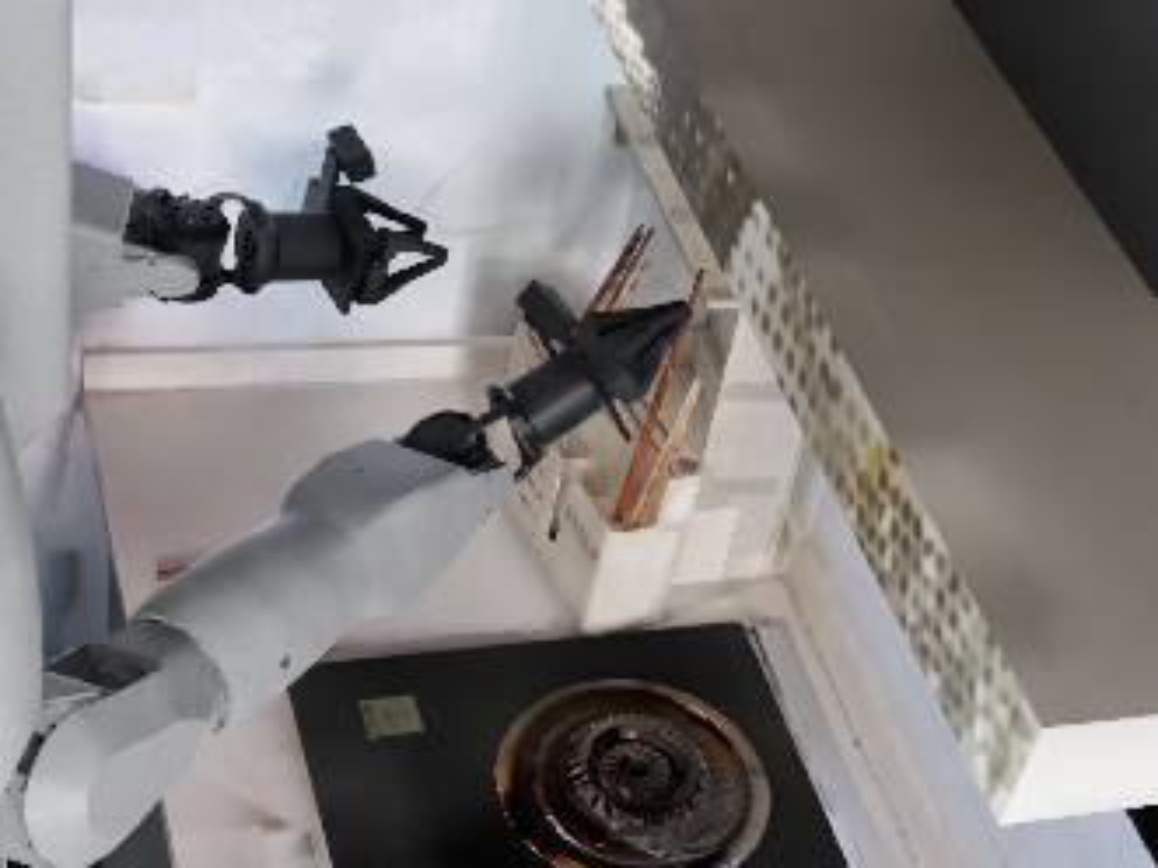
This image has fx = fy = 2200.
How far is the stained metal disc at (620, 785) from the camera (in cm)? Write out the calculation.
Real size ~ 22.4 cm
Edge pixels: (496, 785), (768, 785)
Size in pixels = 768 - 496 = 272 px
Distance = focal length * real size / size in pixels = 2200 * 22.4 / 272 = 181.2 cm
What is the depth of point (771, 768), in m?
1.84
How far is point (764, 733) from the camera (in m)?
1.87
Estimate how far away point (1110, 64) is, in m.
1.14
